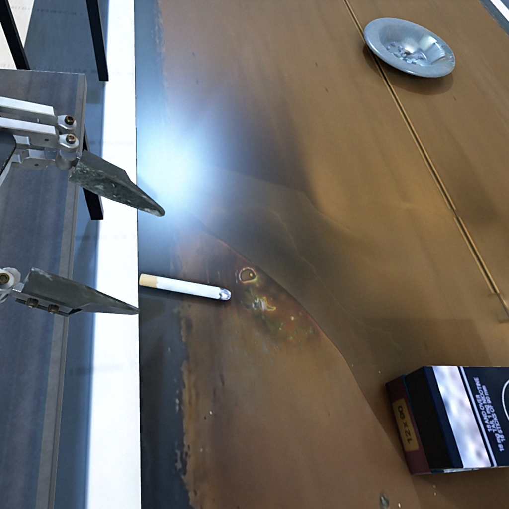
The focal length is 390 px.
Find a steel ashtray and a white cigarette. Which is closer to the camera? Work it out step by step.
Steel ashtray: at (428, 48), depth ≈ 53.0 cm
White cigarette: at (175, 285), depth ≈ 28.0 cm
Comparison: 28.0 < 53.0
Closer to the camera: white cigarette
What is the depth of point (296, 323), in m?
0.29
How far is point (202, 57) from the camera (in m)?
0.44
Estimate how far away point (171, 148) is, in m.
0.36
